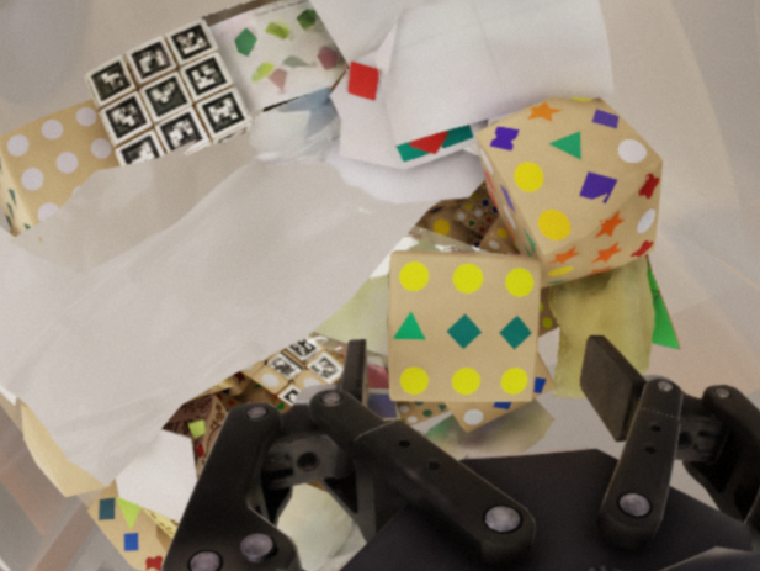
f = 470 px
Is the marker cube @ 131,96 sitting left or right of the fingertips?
Left

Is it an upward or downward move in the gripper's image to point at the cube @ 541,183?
Up

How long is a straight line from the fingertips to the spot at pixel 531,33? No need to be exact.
0.12 m

